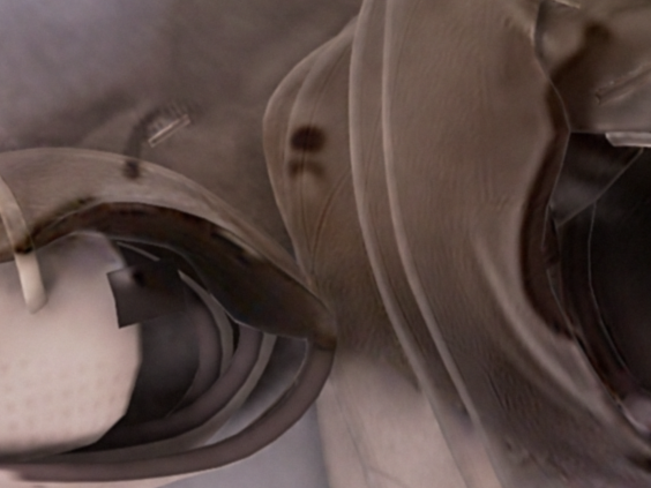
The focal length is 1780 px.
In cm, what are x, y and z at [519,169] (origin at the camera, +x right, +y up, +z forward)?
(4.5, 1.7, 41.8)

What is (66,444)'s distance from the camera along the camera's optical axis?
495mm

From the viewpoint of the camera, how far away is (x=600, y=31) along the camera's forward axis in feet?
1.395

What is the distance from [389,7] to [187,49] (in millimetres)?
137

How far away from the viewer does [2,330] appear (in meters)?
0.490

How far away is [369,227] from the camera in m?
0.508

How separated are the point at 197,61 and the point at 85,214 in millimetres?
156

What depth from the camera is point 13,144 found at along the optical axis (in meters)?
0.613

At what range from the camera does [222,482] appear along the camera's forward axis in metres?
0.596

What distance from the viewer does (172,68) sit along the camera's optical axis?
0.623m

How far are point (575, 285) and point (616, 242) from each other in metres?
0.017

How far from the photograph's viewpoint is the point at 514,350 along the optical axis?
426 mm

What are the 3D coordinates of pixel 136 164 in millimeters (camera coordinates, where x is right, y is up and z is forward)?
(-59, 25, 550)

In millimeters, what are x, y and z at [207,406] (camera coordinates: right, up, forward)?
(-35, -49, 530)

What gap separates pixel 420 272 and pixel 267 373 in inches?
6.19

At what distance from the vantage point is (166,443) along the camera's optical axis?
0.534 metres
